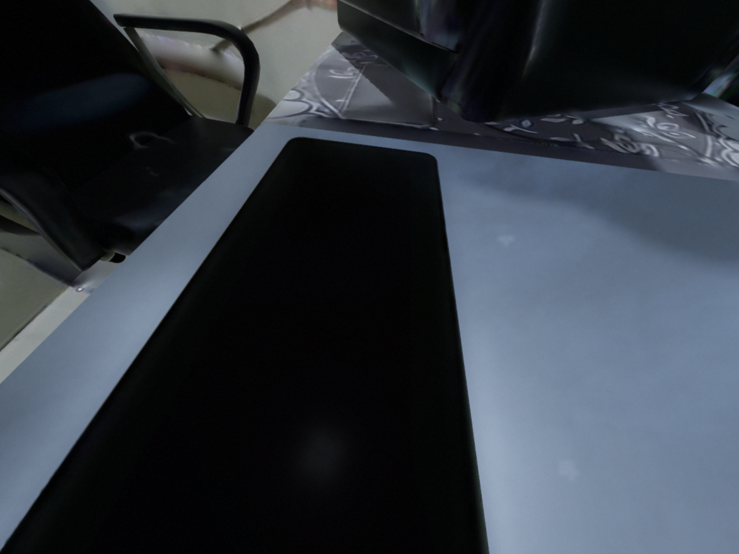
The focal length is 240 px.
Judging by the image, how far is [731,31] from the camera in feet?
0.623

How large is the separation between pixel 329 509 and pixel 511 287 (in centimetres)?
7.4

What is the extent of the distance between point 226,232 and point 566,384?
0.106 m

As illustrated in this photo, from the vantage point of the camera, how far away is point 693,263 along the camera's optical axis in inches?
3.42

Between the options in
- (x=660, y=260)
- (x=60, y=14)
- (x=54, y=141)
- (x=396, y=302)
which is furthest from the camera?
(x=60, y=14)

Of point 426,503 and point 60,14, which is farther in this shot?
point 60,14

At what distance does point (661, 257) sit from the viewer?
88 mm

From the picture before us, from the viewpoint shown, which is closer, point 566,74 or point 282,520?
point 282,520

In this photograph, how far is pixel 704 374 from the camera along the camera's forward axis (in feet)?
0.206

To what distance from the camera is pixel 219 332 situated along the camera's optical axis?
5.8 cm

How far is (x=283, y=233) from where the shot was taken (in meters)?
0.078

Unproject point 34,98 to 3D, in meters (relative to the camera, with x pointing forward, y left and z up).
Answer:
(0.494, 0.659, 0.356)

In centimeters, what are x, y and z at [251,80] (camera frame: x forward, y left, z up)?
(65.4, 31.7, 53.3)

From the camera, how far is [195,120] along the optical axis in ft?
2.471

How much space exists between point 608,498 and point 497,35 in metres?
0.217

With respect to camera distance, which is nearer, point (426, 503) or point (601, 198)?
point (426, 503)

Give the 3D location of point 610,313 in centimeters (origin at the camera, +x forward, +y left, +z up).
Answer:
(7.3, -7.6, -1.1)

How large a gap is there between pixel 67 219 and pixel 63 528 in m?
0.583

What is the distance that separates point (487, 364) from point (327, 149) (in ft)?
0.356

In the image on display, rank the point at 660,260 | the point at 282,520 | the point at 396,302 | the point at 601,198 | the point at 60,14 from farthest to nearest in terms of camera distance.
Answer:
the point at 60,14
the point at 601,198
the point at 660,260
the point at 396,302
the point at 282,520

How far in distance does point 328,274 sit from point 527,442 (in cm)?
6.2

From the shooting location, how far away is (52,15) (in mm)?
533

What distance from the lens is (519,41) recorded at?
5.64 inches
